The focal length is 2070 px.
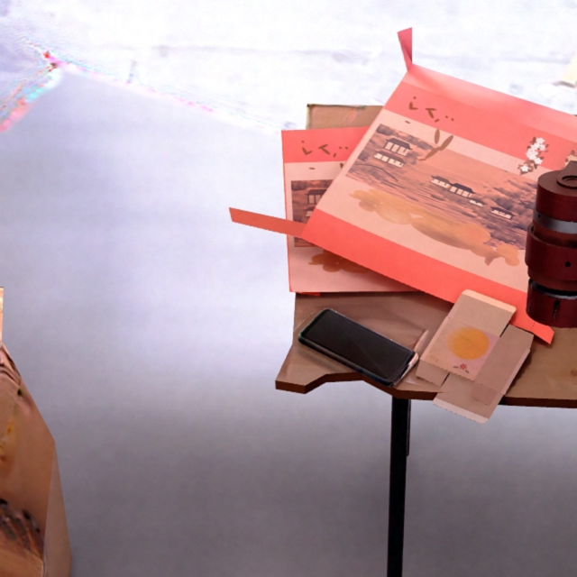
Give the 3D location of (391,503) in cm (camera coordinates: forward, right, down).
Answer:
(314.9, 15.7, 32.7)

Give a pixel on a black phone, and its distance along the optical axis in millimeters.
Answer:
(329, 325), 2914 millimeters

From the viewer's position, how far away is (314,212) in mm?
3023

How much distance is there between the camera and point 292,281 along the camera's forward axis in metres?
2.978

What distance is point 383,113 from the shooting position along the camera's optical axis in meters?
3.185

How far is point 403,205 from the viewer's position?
10.017ft

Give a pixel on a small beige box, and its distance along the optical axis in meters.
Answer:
(458,337), 2.888 meters

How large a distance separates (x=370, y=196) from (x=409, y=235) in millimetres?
92

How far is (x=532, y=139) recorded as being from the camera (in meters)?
3.169

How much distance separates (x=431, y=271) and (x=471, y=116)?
1.124ft

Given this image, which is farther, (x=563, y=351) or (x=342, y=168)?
(x=342, y=168)

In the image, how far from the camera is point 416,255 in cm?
298.6

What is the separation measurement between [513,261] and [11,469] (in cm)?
85.8

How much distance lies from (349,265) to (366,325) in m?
0.116

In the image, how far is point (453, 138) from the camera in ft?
10.370

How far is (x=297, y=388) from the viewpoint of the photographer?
2858 millimetres

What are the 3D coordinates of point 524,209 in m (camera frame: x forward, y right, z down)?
(3.061, 0.349, -0.117)

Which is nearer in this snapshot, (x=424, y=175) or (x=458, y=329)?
(x=458, y=329)
